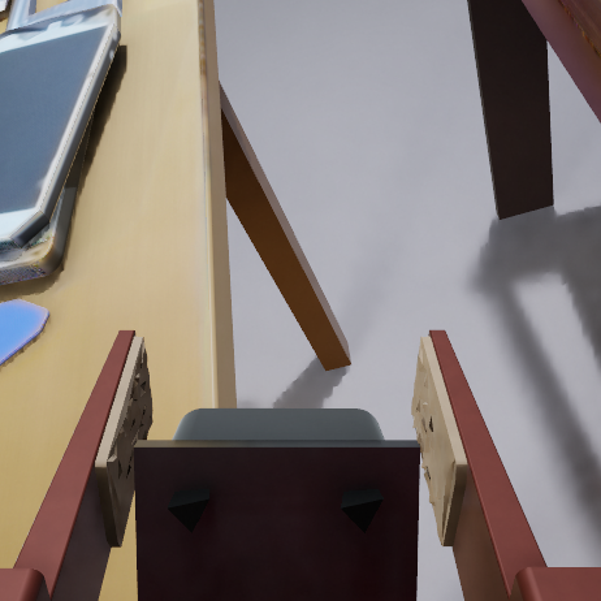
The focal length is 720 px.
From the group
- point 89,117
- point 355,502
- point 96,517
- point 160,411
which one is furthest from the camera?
point 89,117

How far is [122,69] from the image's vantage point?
1.258 feet

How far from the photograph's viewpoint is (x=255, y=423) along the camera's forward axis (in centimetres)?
8.0

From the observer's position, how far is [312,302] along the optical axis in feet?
3.37

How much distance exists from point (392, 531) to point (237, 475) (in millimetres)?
16

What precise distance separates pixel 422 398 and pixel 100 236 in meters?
0.20

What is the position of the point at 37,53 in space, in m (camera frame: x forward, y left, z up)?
(0.376, 0.140, 0.131)

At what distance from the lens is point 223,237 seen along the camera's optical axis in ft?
1.02

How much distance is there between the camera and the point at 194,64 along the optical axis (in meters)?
0.37

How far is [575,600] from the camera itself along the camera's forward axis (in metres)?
0.10

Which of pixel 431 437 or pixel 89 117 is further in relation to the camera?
pixel 89 117

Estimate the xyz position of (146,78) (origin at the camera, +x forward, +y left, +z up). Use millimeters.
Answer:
(372, 80, 116)

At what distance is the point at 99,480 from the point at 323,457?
0.07 meters

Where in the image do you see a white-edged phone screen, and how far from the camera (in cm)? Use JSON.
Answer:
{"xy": [46, 107], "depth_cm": 34.5}

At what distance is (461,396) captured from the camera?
0.14m

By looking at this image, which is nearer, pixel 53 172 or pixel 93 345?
pixel 93 345

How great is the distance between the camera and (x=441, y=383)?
0.14 m
